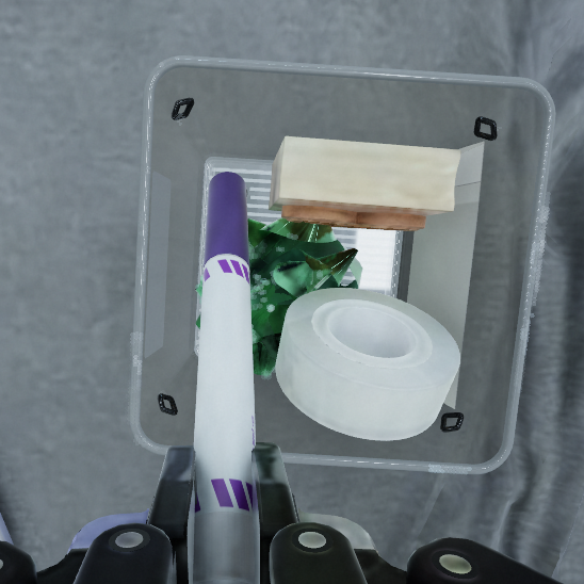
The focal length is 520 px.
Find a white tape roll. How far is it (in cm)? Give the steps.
Position in the image: (353, 391)
Edges: (281, 336), (447, 392)
Size in pixels = √((447 − 281)² + (392 − 336)²) = 175 px
True size ≈ 4.9 cm
Distance = focal length × true size ÷ size in pixels = 520 × 4.9 ÷ 175 = 14.6 cm
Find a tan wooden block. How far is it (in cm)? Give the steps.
Position in the image: (310, 182)
Edges: (270, 178), (453, 192)
Size in pixels = √((453 − 270)² + (192 − 178)²) = 184 px
True size ≈ 5.5 cm
Distance = focal length × true size ÷ size in pixels = 520 × 5.5 ÷ 184 = 15.5 cm
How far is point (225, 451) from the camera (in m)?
0.11
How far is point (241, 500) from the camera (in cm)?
10.3
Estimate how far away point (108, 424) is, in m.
0.22
